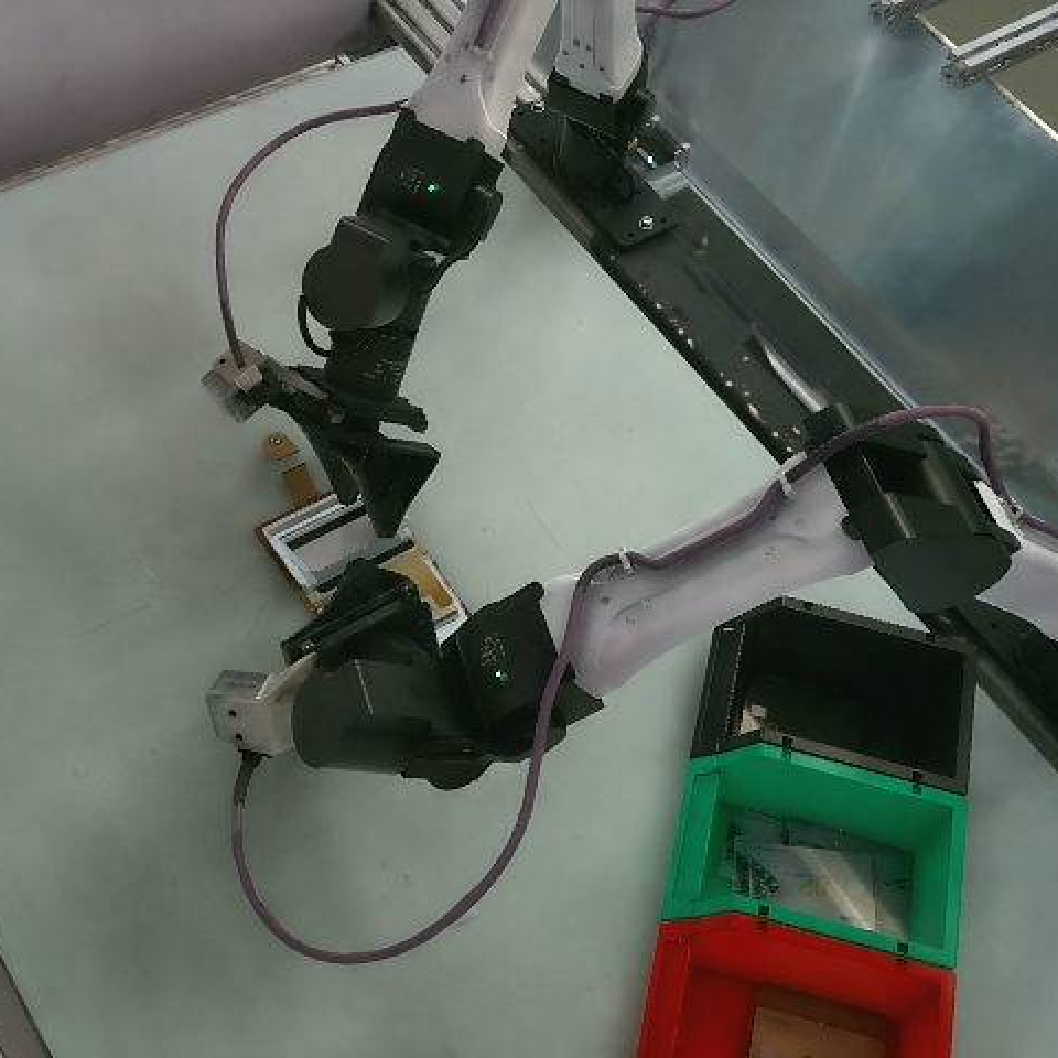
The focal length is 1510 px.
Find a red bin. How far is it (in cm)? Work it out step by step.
Position in the image: (713, 1017)
Edges: (648, 985), (956, 985)
Apparent size = 956 - 648 = 308 px
Real size: about 19.0 cm
Depth = focal length * real size / apparent size = 1510 * 19.0 / 308 = 93.1 cm
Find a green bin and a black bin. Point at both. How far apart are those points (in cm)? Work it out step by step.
Green bin: at (940, 829), depth: about 101.9 cm
Black bin: at (911, 686), depth: about 111.7 cm
Offset in the image plane: about 8.7 cm
Depth offset = 111.7 - 101.9 = 9.8 cm
Straight-line distance = sqrt(offset in the image plane^2 + depth offset^2) = sqrt(8.7^2 + 9.8^2) = 13.1 cm
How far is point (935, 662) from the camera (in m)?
1.085
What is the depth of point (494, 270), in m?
1.349
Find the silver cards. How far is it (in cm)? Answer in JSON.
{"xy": [748, 827], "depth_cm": 106.3}
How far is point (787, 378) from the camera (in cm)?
129.7
